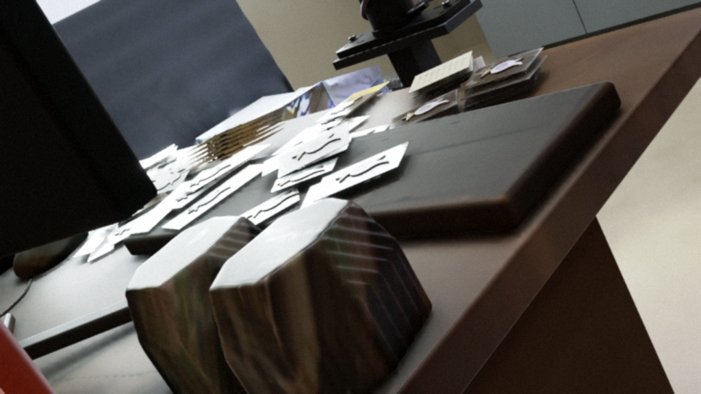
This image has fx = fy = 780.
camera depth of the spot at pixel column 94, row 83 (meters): 1.467
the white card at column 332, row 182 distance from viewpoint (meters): 0.498
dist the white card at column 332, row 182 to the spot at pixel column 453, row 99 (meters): 0.140
